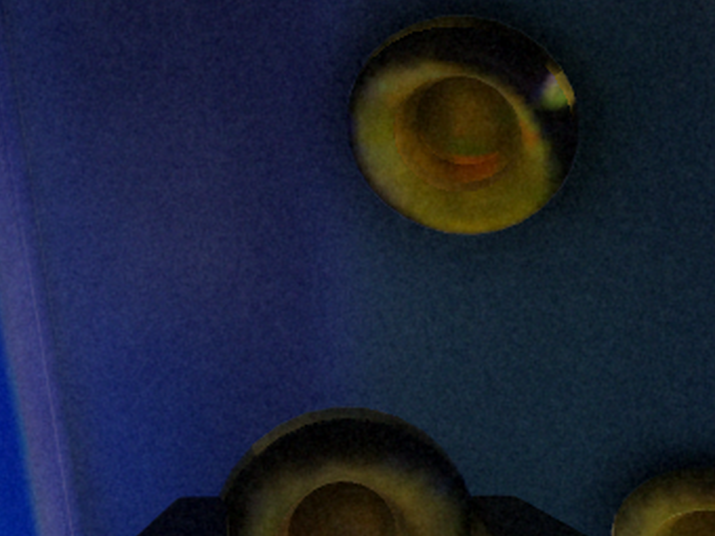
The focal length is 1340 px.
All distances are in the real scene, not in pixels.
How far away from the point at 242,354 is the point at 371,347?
0.053 ft

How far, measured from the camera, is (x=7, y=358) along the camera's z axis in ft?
0.530

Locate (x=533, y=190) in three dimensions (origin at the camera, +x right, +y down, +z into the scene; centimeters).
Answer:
(1.7, -0.7, 13.0)

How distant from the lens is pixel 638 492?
14.9 centimetres

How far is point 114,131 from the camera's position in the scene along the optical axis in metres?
0.146

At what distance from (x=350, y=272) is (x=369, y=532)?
4.5 centimetres

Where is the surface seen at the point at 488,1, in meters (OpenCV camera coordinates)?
(0.012, -0.025, 0.127)

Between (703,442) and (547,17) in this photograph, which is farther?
(703,442)

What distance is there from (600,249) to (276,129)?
0.035m

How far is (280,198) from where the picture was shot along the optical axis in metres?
0.145

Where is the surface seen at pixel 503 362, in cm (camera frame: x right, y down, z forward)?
(1.6, 1.0, 14.9)

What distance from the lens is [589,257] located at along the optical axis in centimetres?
13.9

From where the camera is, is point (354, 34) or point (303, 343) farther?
point (303, 343)

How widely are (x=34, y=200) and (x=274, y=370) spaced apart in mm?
35

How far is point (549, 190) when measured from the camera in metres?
0.130

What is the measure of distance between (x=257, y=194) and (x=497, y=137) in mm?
29

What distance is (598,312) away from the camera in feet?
0.465

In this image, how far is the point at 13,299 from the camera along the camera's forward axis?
161 mm

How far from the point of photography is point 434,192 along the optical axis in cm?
13.4

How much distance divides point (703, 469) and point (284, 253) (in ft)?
0.165

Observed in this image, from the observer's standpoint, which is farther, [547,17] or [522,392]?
[522,392]
